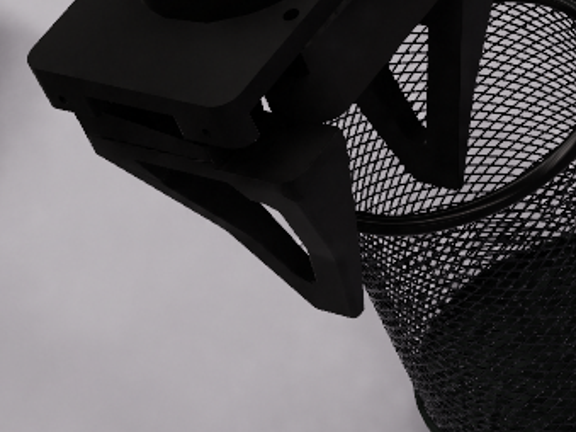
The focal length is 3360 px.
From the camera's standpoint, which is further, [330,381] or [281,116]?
[330,381]

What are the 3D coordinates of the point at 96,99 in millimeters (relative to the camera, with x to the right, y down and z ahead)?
(-44, -27, 770)

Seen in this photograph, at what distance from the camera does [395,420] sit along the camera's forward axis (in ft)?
3.048

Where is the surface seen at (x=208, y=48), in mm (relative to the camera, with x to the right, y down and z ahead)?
(-18, -37, 754)

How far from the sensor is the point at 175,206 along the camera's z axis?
3.390 feet

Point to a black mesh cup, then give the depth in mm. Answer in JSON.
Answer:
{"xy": [571, 385], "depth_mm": 908}

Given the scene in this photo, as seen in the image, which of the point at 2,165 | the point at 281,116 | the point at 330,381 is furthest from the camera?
the point at 2,165

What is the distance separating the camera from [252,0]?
755 millimetres

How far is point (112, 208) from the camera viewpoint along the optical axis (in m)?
1.044

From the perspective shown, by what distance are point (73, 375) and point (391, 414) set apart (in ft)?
0.366

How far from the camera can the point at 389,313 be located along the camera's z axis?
875 mm

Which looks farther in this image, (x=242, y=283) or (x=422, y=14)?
(x=242, y=283)

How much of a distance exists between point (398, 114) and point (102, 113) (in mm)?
99

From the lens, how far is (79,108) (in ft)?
2.537

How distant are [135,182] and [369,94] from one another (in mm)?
221

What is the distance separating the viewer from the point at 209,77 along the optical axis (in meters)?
0.745

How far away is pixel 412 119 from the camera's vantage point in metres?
0.844

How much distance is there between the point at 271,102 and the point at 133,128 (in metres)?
0.034
